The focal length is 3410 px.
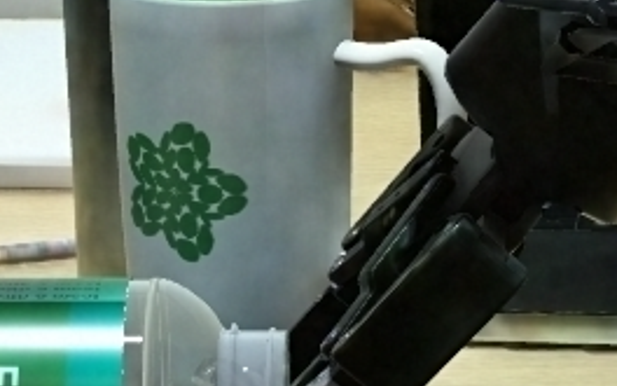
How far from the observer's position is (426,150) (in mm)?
1115

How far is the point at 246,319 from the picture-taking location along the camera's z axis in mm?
1174

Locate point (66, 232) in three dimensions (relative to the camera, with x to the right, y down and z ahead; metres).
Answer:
(-0.105, 0.017, 1.471)

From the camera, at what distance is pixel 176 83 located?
3.782 ft

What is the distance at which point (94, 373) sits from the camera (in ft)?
3.427

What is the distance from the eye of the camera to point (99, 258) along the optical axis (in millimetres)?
1359

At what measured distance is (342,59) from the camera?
1.164 meters

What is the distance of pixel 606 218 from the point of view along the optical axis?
1034 millimetres

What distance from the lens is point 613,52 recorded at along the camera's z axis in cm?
100.9

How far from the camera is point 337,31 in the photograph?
45.88 inches
